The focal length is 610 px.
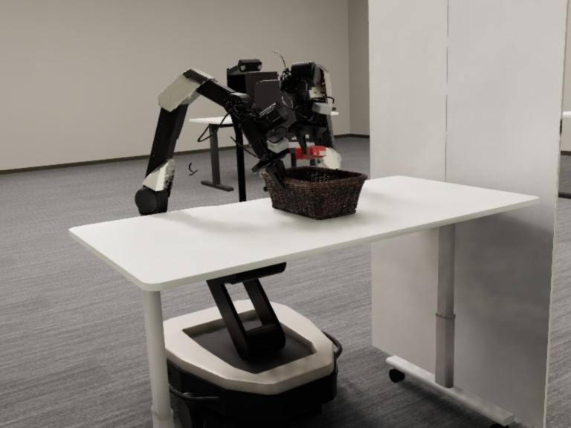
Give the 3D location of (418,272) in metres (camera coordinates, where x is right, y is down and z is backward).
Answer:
(0.490, 0.216, -2.253)

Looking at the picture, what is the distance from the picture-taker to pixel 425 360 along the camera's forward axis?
2290 millimetres

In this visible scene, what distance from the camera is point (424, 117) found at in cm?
211.0

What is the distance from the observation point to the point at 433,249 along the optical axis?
2.17m

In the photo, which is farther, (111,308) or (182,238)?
(111,308)

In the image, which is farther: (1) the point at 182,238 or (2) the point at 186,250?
(1) the point at 182,238

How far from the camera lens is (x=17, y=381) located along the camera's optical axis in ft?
7.86

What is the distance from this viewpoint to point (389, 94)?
2242 mm

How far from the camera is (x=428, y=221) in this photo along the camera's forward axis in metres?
1.52

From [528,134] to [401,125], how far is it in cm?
52.2

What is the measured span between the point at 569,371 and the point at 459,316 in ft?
1.81

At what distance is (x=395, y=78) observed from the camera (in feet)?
7.23

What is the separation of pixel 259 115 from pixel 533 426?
4.332ft

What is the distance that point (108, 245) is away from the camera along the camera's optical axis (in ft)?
4.66

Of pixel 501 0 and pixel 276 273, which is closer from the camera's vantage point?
pixel 501 0

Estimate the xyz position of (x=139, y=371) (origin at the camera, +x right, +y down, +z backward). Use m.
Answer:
(-0.585, 0.630, -2.441)

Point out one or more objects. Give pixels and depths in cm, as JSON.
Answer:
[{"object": "dark brown woven basket", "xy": [328, 195], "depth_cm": 155.8}]

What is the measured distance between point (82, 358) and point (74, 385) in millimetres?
239
